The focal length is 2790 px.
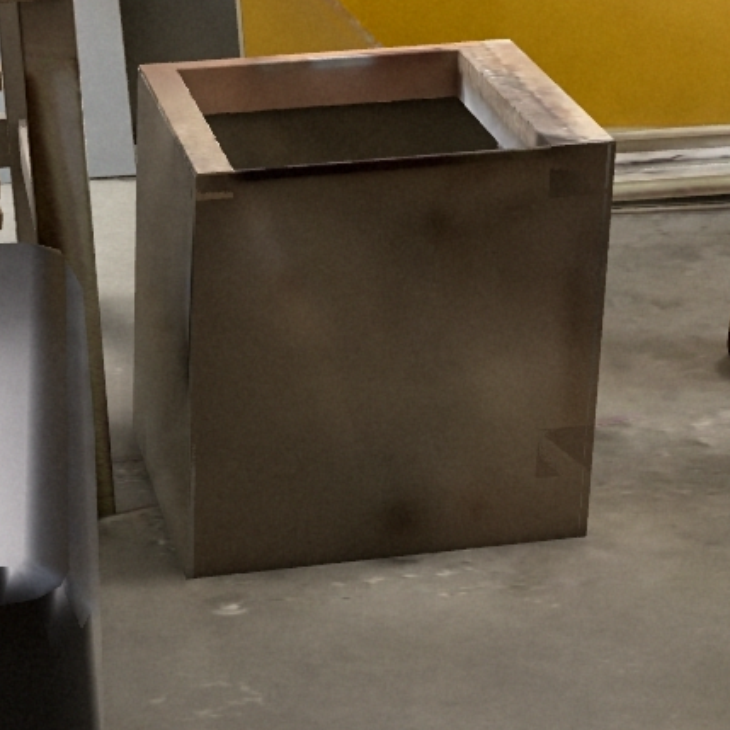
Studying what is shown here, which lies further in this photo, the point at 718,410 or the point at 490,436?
the point at 718,410

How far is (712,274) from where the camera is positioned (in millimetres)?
2735

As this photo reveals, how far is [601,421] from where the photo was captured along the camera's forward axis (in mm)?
2385

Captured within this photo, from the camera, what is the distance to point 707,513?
2.204 m

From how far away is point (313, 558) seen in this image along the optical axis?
2118 millimetres

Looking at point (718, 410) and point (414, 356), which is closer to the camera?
point (414, 356)

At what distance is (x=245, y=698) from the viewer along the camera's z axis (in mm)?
1921

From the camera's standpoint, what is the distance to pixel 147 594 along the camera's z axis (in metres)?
2.076

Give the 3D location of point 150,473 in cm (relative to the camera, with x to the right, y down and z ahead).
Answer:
(-17.5, 8.9, 227.8)

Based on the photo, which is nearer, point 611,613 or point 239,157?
point 611,613

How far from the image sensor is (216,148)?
6.728ft

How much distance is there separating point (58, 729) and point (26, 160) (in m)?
1.054

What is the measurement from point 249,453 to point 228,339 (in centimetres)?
9.2

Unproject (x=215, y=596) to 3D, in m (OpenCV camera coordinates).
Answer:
(-0.111, 0.172, 2.073)

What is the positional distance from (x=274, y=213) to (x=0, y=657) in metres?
0.601

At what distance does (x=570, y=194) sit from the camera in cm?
206.5

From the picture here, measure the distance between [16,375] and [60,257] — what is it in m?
0.241

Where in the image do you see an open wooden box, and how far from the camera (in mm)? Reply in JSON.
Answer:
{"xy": [426, 393], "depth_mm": 2093}
